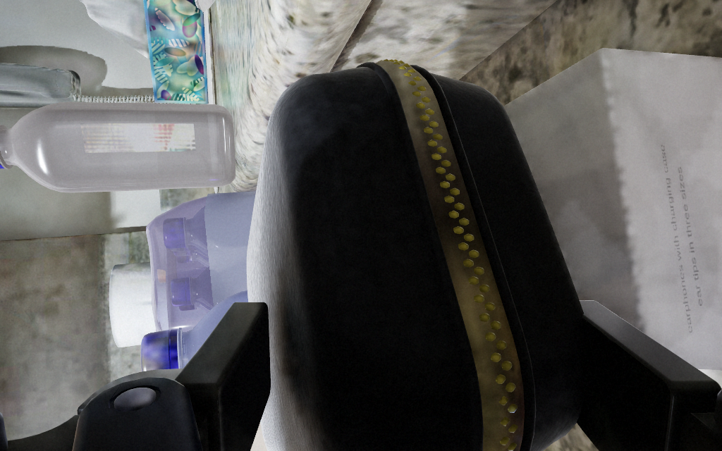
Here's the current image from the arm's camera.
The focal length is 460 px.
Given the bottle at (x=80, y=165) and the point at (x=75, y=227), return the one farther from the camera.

the point at (x=75, y=227)

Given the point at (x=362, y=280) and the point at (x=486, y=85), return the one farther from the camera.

the point at (x=486, y=85)

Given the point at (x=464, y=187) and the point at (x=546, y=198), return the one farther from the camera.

the point at (x=546, y=198)

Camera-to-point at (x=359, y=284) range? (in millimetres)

approx. 77 mm

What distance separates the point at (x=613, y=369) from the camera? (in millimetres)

approx. 76 mm

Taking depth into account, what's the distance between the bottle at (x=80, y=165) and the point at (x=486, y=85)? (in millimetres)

approx. 281 mm

